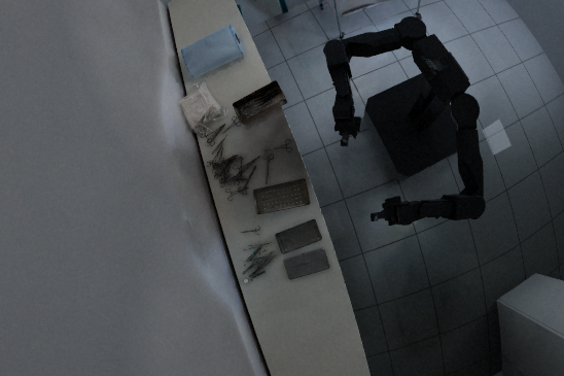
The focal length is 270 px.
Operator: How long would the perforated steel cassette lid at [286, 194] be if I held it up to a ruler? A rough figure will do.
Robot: 0.3 m
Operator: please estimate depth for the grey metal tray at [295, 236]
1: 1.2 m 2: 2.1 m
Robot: 1
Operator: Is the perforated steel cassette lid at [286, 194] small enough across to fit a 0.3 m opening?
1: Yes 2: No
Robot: 1
